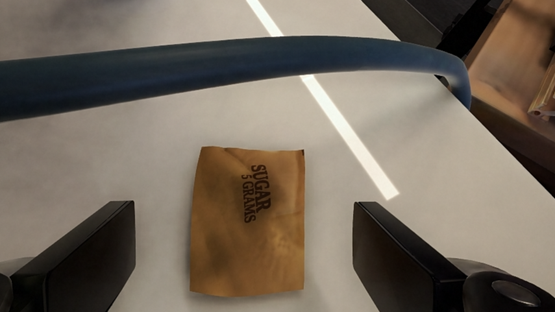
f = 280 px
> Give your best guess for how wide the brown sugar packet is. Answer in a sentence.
From the image, the width of the brown sugar packet is estimated at 4.5 centimeters.
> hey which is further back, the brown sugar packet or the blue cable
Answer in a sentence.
Depth comparison of the brown sugar packet and the blue cable: the farther is the brown sugar packet.
